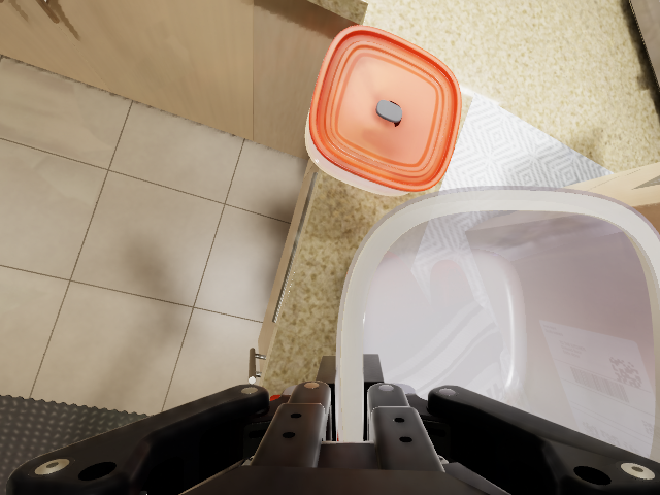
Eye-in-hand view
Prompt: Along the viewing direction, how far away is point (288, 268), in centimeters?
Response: roughly 47.3 centimetres

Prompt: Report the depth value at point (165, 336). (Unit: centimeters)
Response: roughly 115.4 centimetres

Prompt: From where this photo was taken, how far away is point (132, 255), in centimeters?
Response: roughly 114.6 centimetres

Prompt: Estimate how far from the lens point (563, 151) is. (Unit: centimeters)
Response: roughly 48.4 centimetres

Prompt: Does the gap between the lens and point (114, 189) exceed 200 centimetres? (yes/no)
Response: no

